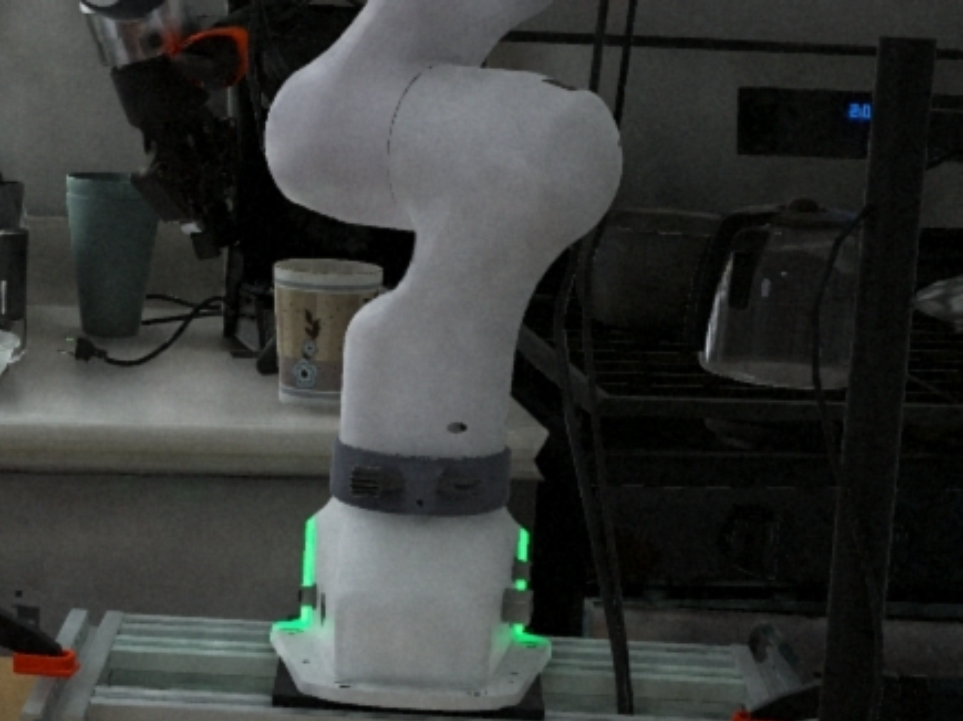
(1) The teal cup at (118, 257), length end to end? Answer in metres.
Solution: 0.13
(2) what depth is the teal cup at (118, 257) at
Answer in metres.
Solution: 2.58
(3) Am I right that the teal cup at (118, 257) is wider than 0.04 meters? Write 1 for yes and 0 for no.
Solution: 1
